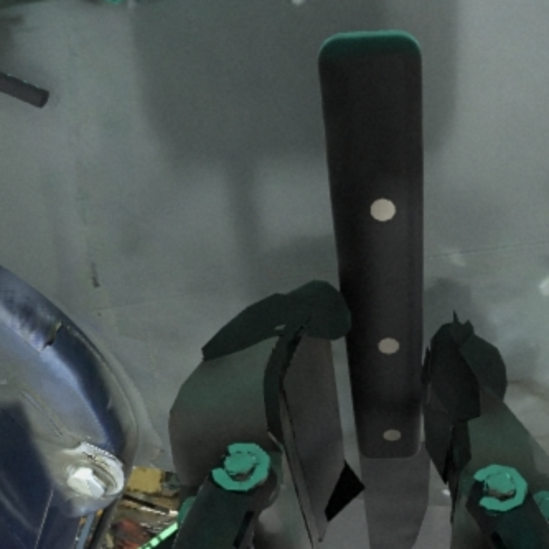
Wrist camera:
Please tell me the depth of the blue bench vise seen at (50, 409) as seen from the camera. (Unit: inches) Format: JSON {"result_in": 7.0}
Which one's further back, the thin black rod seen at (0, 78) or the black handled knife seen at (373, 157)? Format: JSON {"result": "thin black rod"}
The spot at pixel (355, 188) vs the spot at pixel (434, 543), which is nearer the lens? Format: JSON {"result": "spot at pixel (355, 188)"}
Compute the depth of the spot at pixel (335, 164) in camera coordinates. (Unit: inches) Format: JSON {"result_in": 3.6}
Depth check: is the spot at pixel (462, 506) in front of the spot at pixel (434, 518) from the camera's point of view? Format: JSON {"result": true}
